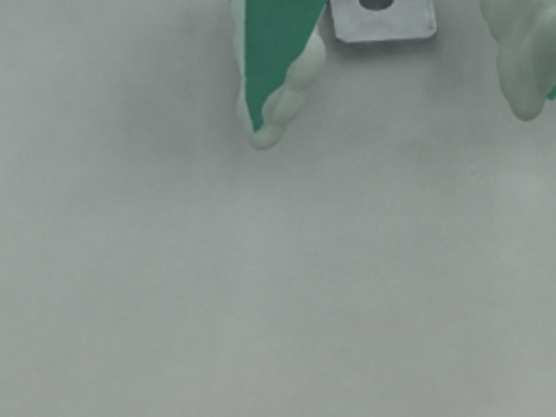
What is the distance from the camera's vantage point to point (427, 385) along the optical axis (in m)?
0.502

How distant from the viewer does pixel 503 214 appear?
0.524 meters

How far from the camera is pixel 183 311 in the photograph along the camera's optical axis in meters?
0.512

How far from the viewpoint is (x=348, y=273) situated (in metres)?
0.517

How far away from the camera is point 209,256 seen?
0.519m

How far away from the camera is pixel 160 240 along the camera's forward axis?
0.521 meters

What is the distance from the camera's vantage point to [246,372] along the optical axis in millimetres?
504

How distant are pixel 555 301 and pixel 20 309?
0.202 ft

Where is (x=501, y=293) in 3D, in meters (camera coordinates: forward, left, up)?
(0.514, -0.026, -0.010)

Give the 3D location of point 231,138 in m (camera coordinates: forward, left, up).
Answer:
(0.535, 0.006, 0.008)

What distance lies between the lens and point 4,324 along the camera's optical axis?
1.676 ft

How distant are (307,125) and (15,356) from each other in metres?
0.052

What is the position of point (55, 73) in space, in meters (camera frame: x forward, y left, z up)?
(0.545, 0.027, 0.016)

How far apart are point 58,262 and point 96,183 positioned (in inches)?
0.57

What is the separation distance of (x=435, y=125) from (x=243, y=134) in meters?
0.023

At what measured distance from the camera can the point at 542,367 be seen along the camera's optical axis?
50.4 cm
